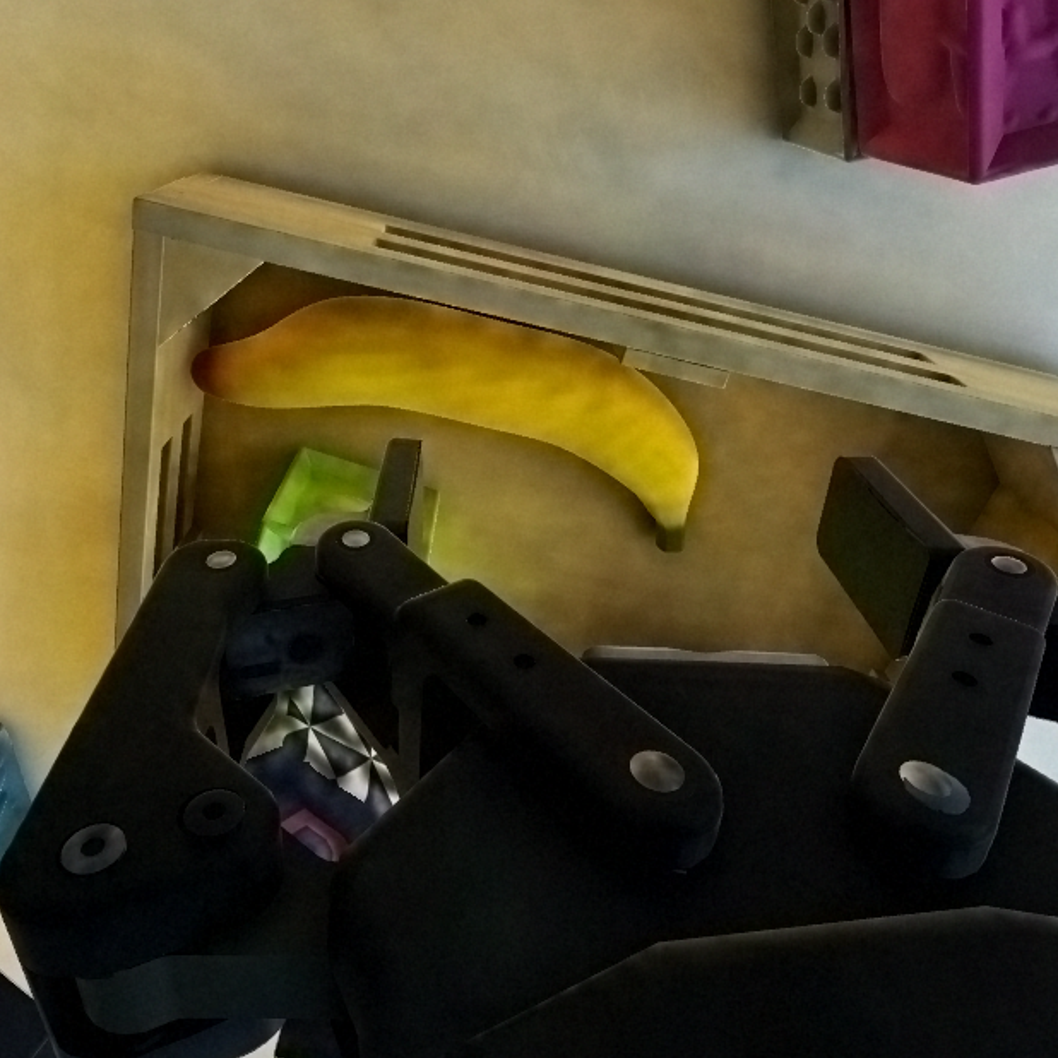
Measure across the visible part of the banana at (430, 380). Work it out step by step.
Physical size ≈ 14.4 cm
Edge pixels: (272, 326), (698, 473)
Size in pixels = √((698 - 272)² + (473 - 326)²) = 451 px
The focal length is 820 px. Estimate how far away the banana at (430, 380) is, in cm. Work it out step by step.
Distance = focal length × physical size / size in pixels = 820 × 14.4 / 451 = 26.2 cm
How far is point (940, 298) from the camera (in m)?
0.27
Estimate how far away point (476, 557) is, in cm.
31.7
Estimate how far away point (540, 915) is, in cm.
7.0
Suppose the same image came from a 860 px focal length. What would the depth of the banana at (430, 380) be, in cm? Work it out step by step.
Distance = focal length × physical size / size in pixels = 860 × 14.4 / 451 = 27.5 cm
